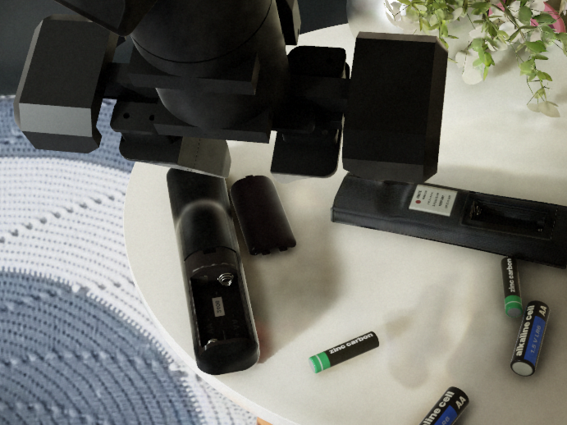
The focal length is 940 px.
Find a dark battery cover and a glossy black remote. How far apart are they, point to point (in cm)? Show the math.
Dark battery cover: at (261, 190), depth: about 67.1 cm
Glossy black remote: at (221, 307), depth: about 58.3 cm
Gap in the image plane: about 7.6 cm
Depth gap = 67.1 - 58.3 = 8.8 cm
Straight-line distance = sqrt(gap in the image plane^2 + depth gap^2) = sqrt(7.6^2 + 8.8^2) = 11.6 cm
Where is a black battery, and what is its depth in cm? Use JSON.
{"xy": [524, 358], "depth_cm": 53.8}
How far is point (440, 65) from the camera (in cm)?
39.2
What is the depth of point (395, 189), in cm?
64.9
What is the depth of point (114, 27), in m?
0.288
